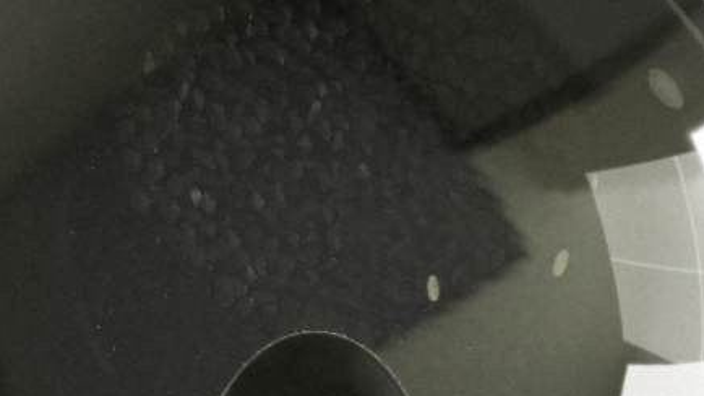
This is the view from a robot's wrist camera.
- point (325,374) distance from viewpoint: 3.2 inches.
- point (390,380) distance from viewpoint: 3.3 inches.
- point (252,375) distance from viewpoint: 3.3 inches.
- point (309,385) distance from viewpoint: 3.2 inches.
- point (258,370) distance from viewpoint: 3.3 inches.
